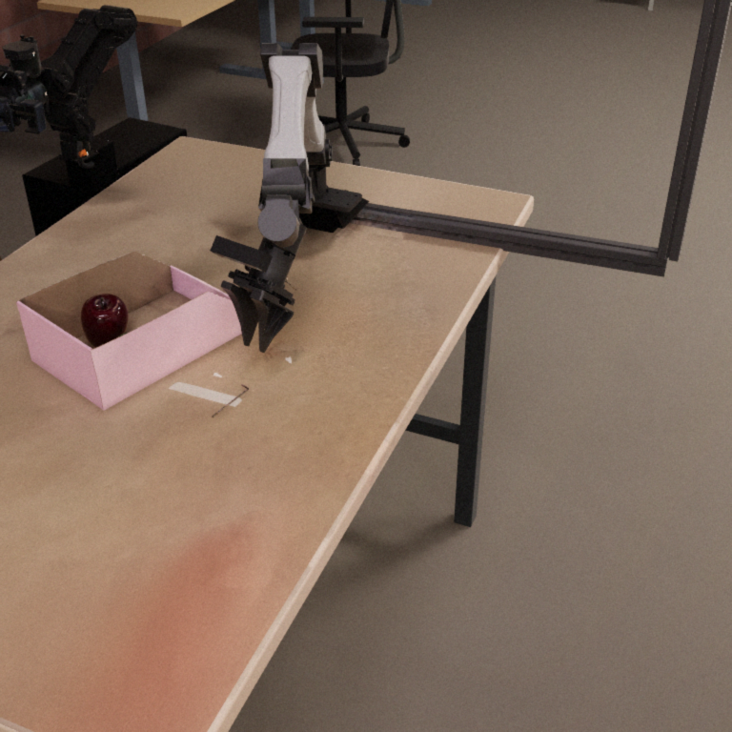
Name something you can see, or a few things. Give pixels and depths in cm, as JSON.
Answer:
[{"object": "pink box", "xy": [193, 310], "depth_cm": 155.3}]

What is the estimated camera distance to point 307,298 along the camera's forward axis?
5.790 ft

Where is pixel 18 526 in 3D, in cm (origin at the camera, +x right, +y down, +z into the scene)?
(-47.1, 21.8, 129.3)

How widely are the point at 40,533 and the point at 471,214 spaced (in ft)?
3.75

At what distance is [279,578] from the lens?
1215 millimetres

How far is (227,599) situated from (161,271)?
0.76m

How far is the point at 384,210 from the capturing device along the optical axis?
6.523 feet

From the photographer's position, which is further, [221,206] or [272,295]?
[221,206]

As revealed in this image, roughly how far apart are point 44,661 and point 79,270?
933mm

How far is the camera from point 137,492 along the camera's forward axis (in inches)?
52.98

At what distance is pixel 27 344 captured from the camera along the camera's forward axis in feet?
5.41

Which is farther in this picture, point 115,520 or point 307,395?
point 307,395

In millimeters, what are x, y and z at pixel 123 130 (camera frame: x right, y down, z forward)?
(-641, -623, 2517)

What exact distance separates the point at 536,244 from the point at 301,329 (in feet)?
1.71

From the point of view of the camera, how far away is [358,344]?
5.386 ft

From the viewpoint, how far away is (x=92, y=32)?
6.803ft

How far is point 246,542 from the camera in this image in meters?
1.26

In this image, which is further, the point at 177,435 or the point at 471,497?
the point at 471,497
